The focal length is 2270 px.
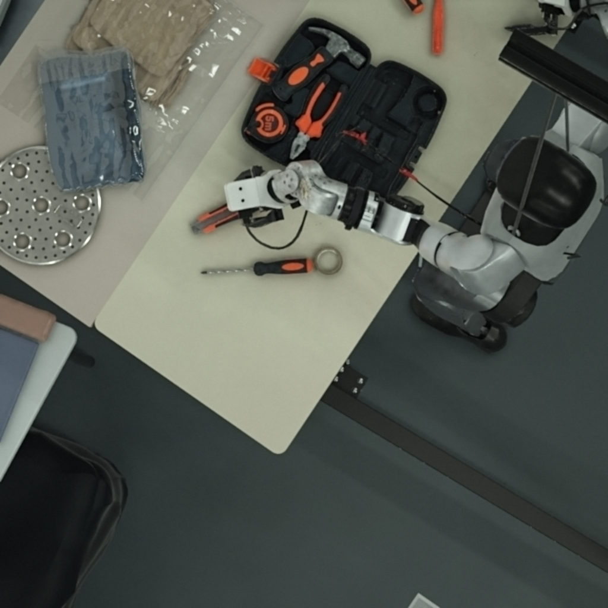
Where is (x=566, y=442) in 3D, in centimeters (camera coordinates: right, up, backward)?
(52.6, -27.8, -455.3)

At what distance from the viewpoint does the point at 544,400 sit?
4561 millimetres

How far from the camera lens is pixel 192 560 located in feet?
14.986

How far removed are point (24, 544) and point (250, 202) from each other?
36.51 inches

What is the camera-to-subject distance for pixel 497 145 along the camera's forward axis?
4123 millimetres

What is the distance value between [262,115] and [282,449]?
0.561 metres

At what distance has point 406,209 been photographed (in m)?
3.618

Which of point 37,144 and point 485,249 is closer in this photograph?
point 485,249

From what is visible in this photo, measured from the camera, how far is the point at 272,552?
4.562 meters

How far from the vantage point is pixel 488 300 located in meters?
3.887

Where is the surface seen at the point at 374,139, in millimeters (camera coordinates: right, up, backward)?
(118, 276, -3809)

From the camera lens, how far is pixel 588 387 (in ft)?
14.956

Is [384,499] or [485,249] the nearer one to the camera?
[485,249]

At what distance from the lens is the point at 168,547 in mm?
4571

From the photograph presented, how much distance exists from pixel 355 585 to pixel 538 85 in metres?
1.074

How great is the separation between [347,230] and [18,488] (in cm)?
95.8

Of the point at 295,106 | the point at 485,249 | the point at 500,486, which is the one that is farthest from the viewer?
the point at 500,486
